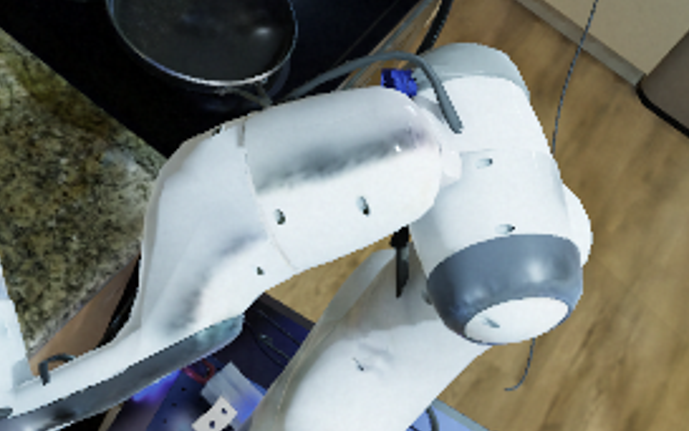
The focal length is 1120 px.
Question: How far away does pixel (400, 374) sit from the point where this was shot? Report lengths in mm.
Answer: ~956 millimetres.

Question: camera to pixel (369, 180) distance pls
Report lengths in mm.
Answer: ~687 millimetres.

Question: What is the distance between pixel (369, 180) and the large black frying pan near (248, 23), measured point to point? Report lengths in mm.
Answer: ~941 millimetres.

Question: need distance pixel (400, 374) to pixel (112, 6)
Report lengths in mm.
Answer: ~773 millimetres.

